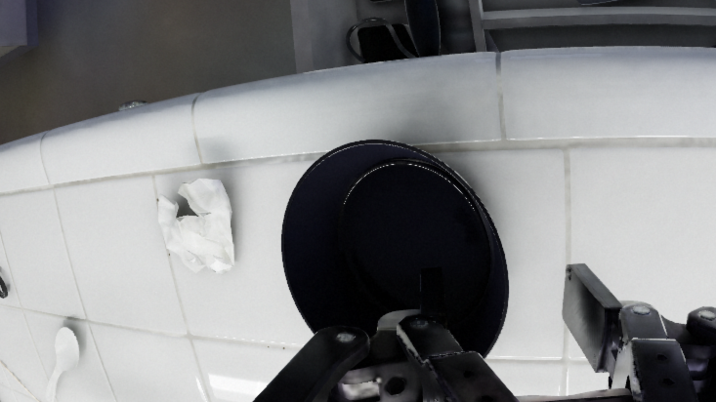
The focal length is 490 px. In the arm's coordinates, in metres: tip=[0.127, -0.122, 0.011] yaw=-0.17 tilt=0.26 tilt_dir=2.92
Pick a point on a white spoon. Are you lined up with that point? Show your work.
White spoon: at (65, 338)
Spot straight below the gripper: (504, 286)
Offset right in the picture ≈ -0.343 m
Offset up in the picture ≈ -0.100 m
Picture right, in the arm's axes = (cos(yaw), sin(yaw)) = (cos(-0.17), sin(-0.17)) = (0.986, -0.169)
Picture up, in the arm's axes = (-sin(yaw), cos(yaw)) = (0.169, 0.986)
Move = offset right × picture right + offset up × picture up = -0.343 × (0.986, -0.169) + (-0.100) × (0.169, 0.986) = (-0.355, -0.041) m
Target = tip + move = (0.127, -0.122) + (-0.355, -0.041) = (-0.228, -0.163) m
Distance to move = √((-0.355)² + (-0.041)²) = 0.357 m
Lined up (within 0.02 m)? 0.357 ≥ 0.02, so no
